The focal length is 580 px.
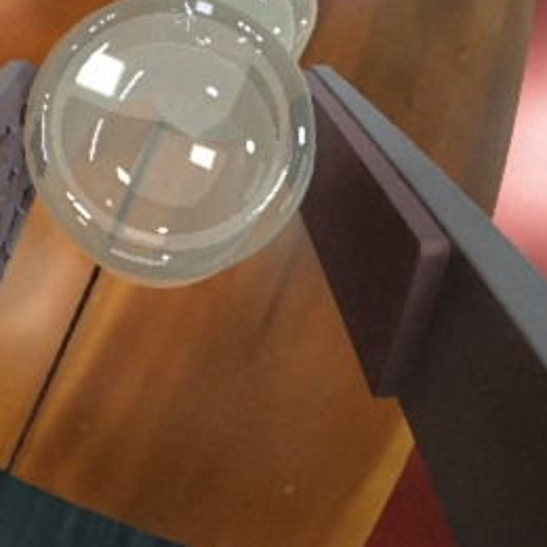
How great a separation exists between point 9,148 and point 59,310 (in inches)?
5.11

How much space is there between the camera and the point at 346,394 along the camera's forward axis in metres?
0.21

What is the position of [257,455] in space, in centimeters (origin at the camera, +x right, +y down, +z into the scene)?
(-0.4, 6.5, 20.2)

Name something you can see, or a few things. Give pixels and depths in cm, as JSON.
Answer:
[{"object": "clear cup", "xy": [154, 175], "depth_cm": 7.5}]

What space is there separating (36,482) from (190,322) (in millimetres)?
80

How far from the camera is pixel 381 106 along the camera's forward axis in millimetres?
210

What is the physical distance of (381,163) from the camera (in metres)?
0.06

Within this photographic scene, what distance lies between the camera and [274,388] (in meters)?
0.20

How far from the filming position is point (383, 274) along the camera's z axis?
0.187ft

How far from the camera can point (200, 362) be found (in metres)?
0.20

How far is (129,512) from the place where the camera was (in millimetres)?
193

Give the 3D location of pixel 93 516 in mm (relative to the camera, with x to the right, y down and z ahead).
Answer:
(-190, 288, 609)

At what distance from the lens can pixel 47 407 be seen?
18.7 cm

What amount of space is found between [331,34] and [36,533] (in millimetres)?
628
